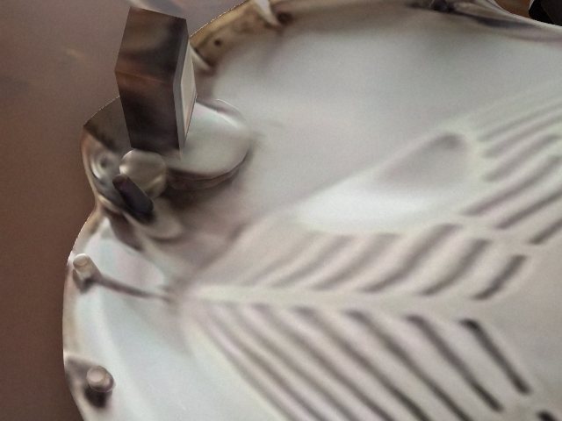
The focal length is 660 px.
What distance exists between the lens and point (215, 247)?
206mm

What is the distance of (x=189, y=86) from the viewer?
21.4 centimetres

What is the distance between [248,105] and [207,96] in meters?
0.015

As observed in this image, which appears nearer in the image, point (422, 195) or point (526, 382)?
point (526, 382)

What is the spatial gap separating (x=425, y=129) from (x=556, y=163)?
0.145ft

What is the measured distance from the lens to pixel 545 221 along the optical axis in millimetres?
189

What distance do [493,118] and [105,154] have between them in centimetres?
13.2

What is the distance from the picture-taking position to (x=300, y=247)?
20.1cm

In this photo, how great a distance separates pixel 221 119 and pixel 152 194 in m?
0.038

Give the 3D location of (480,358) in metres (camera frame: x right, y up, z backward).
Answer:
(0.051, -0.038, -0.167)

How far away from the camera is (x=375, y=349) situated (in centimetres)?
17.2

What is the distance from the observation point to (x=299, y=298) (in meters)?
0.187

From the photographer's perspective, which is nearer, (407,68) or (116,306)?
(116,306)

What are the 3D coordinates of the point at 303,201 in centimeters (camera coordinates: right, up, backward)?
(0.7, 0.3, -21.5)

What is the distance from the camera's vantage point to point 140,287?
0.193 meters

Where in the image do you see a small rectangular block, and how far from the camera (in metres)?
[143, 48], 0.192 metres

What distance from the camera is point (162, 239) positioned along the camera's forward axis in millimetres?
209
